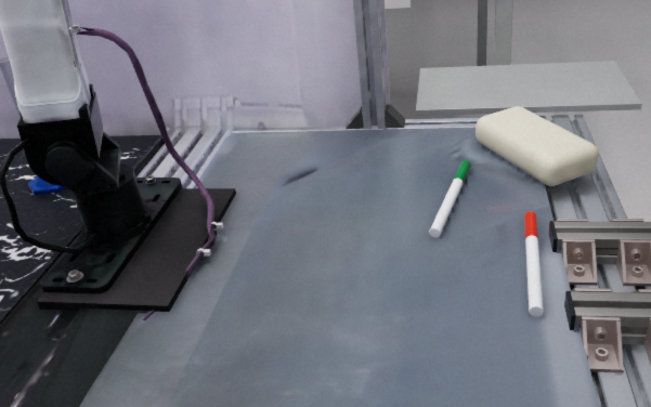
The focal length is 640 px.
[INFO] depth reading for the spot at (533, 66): 990 mm
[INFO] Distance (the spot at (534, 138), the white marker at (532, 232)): 152 mm
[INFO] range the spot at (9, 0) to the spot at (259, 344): 351 mm
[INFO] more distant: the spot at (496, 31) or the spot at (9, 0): The spot at (496, 31)
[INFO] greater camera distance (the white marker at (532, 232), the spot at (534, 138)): The spot at (534, 138)
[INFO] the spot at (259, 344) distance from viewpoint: 537 mm
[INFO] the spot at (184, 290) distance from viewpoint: 610 mm
